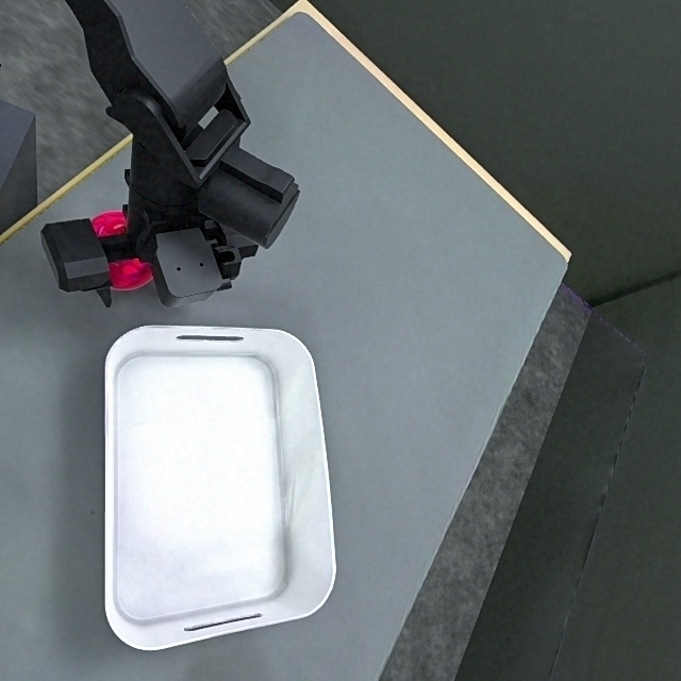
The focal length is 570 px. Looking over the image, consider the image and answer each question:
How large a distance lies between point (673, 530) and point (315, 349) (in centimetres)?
104.5

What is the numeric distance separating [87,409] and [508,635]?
1.308m

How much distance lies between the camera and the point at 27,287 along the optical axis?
0.584m

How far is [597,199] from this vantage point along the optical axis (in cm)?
183.6

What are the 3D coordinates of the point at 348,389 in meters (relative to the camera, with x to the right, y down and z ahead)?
(0.010, 0.063, 0.719)

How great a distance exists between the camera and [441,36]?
5.537ft

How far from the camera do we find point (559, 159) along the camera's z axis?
5.892ft

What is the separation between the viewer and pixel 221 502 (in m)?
0.608

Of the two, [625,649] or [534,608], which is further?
[534,608]

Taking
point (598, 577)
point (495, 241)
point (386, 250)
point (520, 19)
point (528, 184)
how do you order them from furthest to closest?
point (528, 184)
point (520, 19)
point (598, 577)
point (495, 241)
point (386, 250)

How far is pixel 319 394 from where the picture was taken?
699mm

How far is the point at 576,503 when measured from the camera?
1569mm

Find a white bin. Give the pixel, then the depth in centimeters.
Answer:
[210, 413], 63.0 centimeters

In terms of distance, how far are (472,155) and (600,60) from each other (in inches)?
19.73

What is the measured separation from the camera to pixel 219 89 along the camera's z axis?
0.394 m

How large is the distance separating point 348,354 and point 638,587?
0.979 meters

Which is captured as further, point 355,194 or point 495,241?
point 495,241

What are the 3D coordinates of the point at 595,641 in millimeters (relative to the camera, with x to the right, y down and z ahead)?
(560, 661, 1248)
